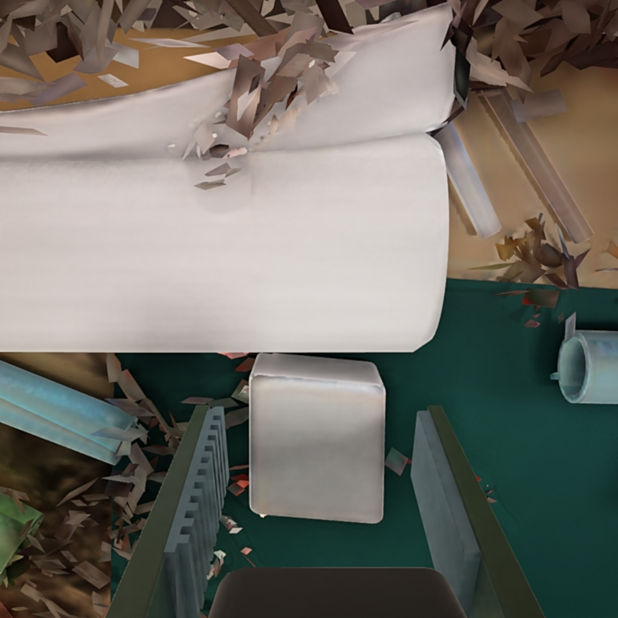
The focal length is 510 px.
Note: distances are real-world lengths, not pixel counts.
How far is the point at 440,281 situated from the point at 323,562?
0.113m

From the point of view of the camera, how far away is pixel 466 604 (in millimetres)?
100

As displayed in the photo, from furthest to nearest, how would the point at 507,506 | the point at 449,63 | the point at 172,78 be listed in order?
the point at 507,506 → the point at 172,78 → the point at 449,63

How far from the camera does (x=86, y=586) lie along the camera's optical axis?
181mm

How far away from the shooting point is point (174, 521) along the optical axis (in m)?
0.101

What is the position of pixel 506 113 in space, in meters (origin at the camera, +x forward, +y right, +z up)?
(0.143, 0.055, 0.055)

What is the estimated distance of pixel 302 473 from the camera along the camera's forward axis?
14.5cm

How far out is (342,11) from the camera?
3.47 inches

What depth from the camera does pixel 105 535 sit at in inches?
6.97

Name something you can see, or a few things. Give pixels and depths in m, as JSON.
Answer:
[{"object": "white eraser", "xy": [329, 460], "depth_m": 0.144}]

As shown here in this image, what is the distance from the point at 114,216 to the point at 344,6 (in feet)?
0.270

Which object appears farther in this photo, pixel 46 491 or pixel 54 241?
pixel 46 491

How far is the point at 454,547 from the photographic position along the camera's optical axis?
101 mm

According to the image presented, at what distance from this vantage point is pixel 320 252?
4.53 inches

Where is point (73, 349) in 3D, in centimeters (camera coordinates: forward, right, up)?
(13.3, -6.1, -1.1)

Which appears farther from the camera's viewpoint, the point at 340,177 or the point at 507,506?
the point at 507,506

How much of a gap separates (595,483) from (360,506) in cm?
8.3

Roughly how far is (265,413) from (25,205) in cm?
7.8
